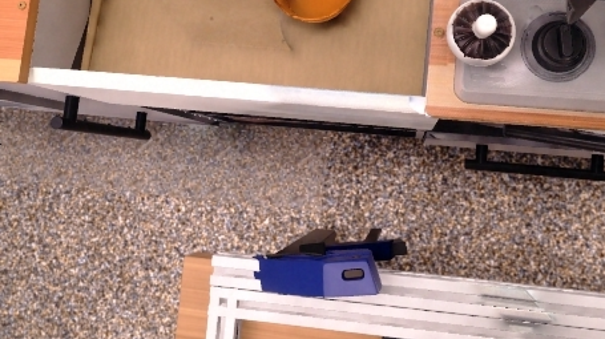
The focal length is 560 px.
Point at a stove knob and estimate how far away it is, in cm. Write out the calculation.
Pixel: (552, 52)
Edge pixels: (559, 20), (559, 73)
Apparent span = 73 - 20 = 53 px
Real span: about 3.6 cm
Distance from the camera = focal length * real span / apparent span = 560 * 3.6 / 53 = 38.0 cm
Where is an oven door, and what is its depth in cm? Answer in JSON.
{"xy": [474, 141], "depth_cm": 73.9}
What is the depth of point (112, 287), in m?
0.962
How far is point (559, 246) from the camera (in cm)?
88.3
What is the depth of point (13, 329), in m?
0.976
